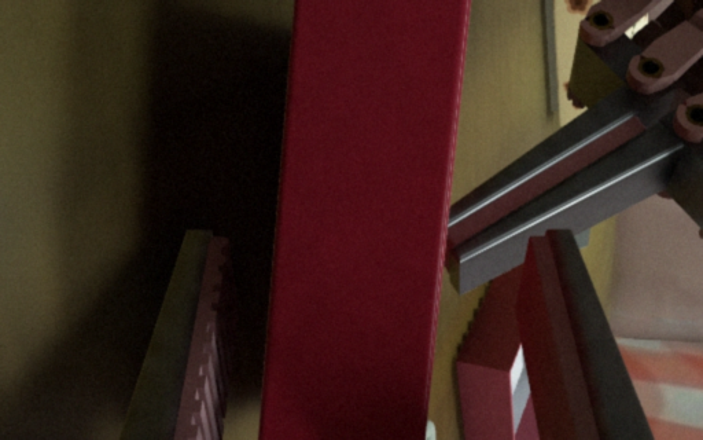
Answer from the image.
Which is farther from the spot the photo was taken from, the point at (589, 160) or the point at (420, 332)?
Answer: the point at (589, 160)
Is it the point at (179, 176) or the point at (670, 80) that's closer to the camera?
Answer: the point at (179, 176)
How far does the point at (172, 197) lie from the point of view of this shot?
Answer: 0.147 metres
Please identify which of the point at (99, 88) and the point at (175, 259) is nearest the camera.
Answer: the point at (99, 88)
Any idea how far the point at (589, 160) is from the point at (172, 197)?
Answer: 0.102 metres
